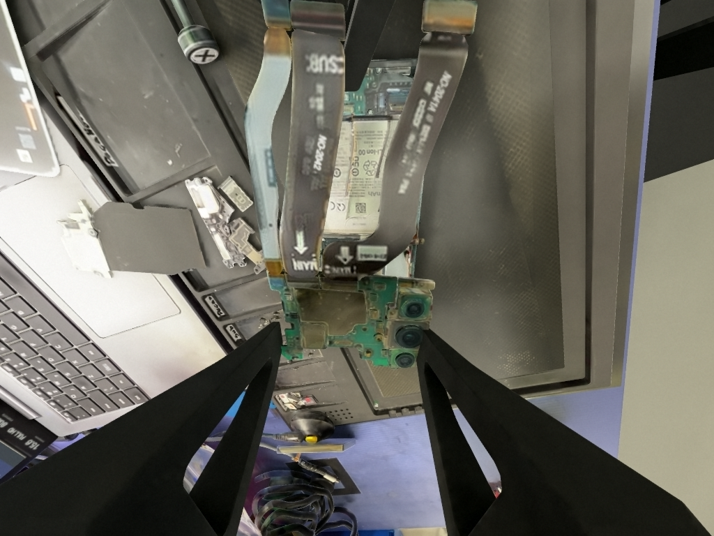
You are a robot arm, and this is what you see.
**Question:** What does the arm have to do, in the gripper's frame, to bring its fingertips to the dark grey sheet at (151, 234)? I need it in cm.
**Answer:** Left: 14.0 centimetres / up: 1.4 centimetres / forward: 8.3 centimetres.

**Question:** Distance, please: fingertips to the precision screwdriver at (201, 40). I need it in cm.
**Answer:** 15.2 centimetres.

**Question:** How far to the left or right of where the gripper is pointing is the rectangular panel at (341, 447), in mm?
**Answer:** Left: 11 millimetres.

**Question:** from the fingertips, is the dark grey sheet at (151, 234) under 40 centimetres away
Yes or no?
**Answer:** Yes.

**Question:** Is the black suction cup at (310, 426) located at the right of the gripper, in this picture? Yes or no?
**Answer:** No.

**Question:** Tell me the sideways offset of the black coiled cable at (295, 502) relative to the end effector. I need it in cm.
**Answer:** Left: 6.3 centimetres.

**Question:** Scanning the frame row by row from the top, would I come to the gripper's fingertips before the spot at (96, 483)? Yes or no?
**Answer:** Yes.

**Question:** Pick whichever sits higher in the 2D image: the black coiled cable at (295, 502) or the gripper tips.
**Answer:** The gripper tips.

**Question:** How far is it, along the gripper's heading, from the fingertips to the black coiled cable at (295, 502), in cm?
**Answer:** 2.8 centimetres.

